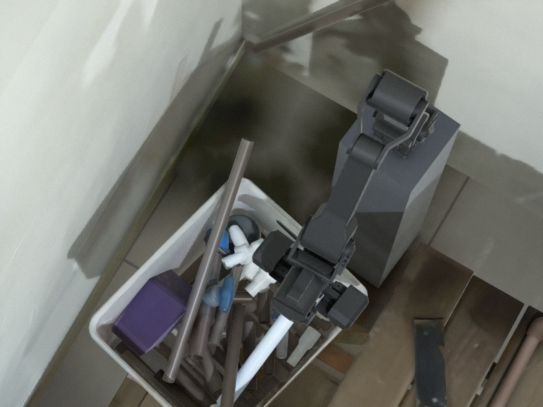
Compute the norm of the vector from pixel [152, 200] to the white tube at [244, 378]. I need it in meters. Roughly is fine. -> The white tube at [244, 378] lies at a distance from pixel [152, 200] of about 0.7m.
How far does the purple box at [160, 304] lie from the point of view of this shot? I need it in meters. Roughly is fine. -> The purple box at [160, 304] appears at a camera distance of 2.9m.
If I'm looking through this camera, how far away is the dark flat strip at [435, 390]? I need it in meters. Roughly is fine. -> The distance between the camera and the dark flat strip at [435, 390] comes out to 2.7m.
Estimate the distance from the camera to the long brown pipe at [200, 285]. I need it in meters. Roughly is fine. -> The z-distance from the camera to the long brown pipe at [200, 285] is 2.8m.
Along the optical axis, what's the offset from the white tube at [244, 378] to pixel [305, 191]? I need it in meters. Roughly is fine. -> Subtracting the depth of the white tube at [244, 378] from that of pixel [305, 191] gives 0.7m.
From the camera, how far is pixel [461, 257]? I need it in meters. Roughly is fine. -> The camera sees pixel [461, 257] at a depth of 3.5m.
